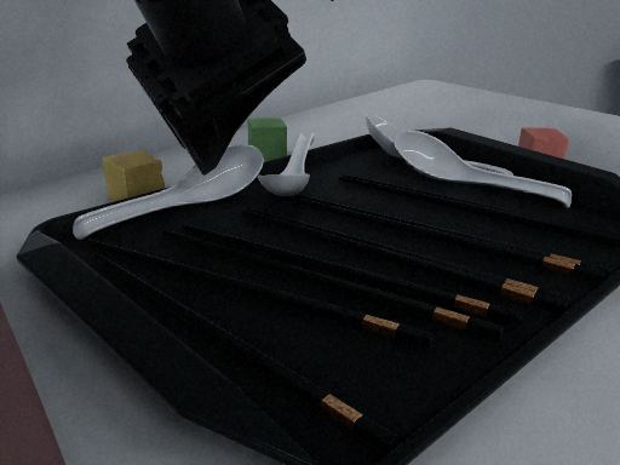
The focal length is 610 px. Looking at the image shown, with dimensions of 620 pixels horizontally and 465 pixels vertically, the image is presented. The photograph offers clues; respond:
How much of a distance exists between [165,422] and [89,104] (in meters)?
0.34

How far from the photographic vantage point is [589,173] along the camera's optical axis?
1.661 ft

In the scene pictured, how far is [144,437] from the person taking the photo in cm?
26.4

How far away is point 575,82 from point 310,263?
1.51 m

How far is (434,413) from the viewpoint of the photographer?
28.0 centimetres

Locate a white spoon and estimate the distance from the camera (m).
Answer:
[248, 164], 0.506 m

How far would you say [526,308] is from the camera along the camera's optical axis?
1.195 ft

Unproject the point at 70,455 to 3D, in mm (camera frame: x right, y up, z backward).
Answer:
(-99, -93, -254)

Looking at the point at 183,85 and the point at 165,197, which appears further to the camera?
the point at 165,197

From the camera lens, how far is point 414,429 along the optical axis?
0.27 metres

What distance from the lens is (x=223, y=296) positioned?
362 mm

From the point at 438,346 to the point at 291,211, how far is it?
189mm

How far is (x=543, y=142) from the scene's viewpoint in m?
0.59

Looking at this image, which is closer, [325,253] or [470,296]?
[470,296]

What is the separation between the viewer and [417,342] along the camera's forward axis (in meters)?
0.32

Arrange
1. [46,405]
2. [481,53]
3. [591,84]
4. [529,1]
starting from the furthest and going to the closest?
[591,84], [529,1], [481,53], [46,405]

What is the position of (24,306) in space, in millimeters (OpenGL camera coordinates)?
(-164, -43, -350)

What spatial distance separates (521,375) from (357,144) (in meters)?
0.35
